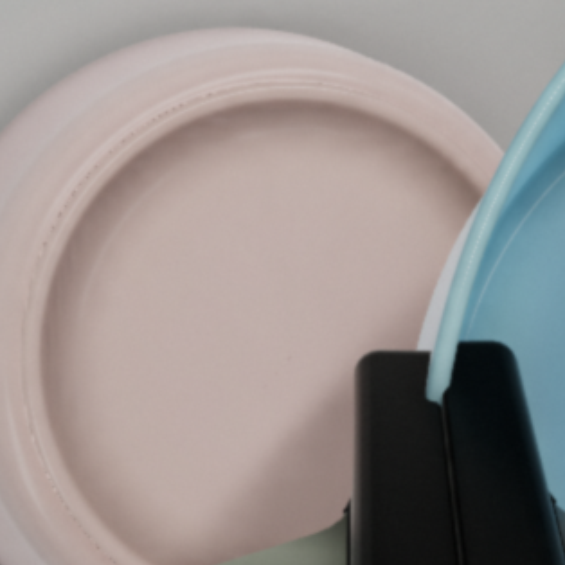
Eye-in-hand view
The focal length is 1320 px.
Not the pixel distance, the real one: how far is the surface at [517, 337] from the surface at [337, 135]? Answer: 68 millimeters
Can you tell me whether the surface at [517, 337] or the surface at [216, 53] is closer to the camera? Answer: The surface at [517, 337]
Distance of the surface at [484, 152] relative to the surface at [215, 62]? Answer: 47 millimeters
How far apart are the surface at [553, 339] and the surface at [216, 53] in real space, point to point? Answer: 84 millimeters
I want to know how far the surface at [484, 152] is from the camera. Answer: 215 millimeters
